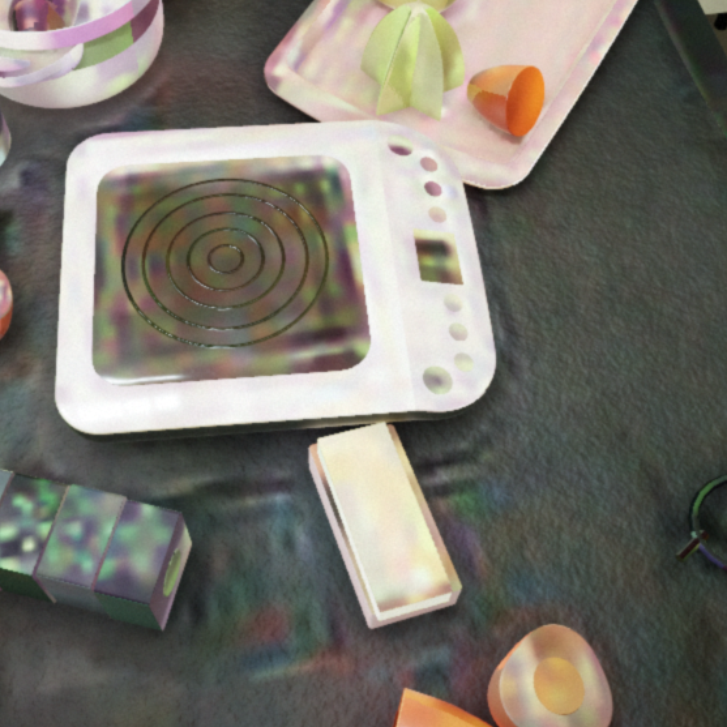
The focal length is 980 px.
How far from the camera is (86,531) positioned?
1.177 feet

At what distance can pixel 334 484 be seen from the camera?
376 millimetres

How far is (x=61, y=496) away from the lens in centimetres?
36.5

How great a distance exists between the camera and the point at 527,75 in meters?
0.485

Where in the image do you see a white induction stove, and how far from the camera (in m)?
[244,260], 0.425 m

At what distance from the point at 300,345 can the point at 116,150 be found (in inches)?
5.28

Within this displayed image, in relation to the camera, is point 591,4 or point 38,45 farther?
point 591,4

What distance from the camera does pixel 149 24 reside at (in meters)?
0.493

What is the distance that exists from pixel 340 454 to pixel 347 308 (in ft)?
0.220

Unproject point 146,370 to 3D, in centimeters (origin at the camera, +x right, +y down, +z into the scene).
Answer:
(-8.7, 0.3, 39.6)

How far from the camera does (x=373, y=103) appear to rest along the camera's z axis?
0.515 m

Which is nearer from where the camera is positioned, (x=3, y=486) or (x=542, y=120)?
(x=3, y=486)

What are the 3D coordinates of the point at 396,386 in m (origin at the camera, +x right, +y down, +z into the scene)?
(0.013, 0.010, 0.397)

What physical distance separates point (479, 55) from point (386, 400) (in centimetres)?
23.5

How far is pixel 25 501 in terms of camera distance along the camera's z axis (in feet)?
1.193

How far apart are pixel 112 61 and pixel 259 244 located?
135 mm

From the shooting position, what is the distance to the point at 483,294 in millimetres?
435

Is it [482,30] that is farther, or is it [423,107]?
[482,30]
